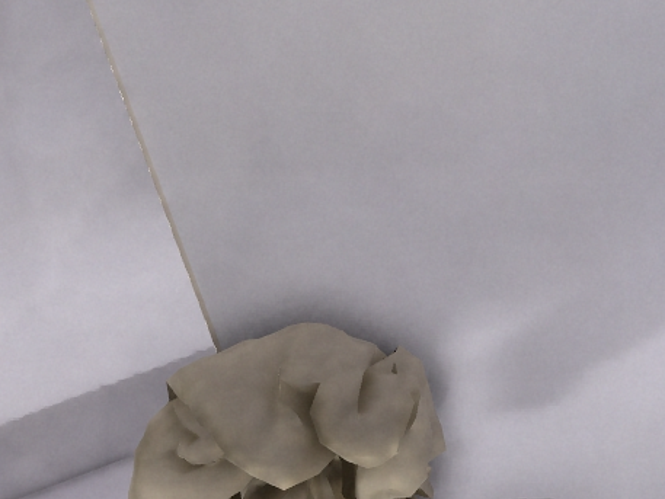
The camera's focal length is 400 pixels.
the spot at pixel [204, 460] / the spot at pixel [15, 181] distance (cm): 28.1
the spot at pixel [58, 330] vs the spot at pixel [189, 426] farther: spot at pixel [58, 330]
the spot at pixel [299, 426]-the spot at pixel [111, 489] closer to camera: spot at pixel [299, 426]
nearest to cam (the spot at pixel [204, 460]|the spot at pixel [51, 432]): spot at pixel [204, 460]
